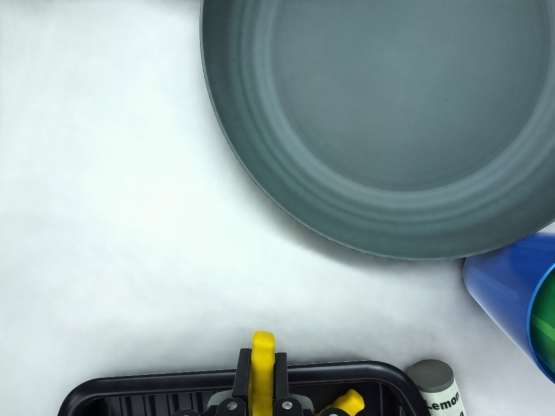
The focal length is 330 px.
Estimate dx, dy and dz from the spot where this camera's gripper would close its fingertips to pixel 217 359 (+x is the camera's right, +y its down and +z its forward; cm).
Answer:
(-3.6, 2.0, 5.7)

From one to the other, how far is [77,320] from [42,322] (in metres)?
0.026

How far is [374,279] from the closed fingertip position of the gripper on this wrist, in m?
0.098

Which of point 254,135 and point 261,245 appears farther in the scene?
point 261,245

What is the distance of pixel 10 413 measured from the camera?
243mm

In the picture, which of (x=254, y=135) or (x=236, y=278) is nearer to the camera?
(x=254, y=135)

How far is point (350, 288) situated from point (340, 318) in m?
0.023

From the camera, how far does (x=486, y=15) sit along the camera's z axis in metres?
0.202

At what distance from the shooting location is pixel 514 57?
204mm

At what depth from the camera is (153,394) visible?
8.17 inches

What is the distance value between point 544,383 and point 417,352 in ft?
0.308

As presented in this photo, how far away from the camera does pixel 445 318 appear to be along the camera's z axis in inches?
9.02

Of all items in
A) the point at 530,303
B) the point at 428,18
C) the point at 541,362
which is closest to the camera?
the point at 530,303

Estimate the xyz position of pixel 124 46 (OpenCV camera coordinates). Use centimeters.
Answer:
(-10.1, -10.6, 21.4)

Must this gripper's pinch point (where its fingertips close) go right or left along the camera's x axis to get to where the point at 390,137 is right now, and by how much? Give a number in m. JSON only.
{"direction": "right", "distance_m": 0.080}

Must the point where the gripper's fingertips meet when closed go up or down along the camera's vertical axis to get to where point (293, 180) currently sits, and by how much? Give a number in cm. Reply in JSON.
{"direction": "up", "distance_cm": 10.7}

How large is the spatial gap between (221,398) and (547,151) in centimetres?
23.6

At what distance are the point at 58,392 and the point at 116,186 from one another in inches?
6.32

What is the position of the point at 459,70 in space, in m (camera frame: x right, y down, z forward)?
(0.115, -0.087, 0.206)

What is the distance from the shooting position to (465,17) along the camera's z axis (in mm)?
202

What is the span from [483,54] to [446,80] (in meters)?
0.027

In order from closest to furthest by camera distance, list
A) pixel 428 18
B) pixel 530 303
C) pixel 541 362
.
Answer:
pixel 530 303 → pixel 541 362 → pixel 428 18

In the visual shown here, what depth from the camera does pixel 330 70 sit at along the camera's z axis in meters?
0.207

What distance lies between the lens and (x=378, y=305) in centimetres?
22.9

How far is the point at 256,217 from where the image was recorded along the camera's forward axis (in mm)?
224

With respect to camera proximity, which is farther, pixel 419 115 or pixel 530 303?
pixel 419 115

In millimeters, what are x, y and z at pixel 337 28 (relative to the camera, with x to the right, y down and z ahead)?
(38, -112, 204)
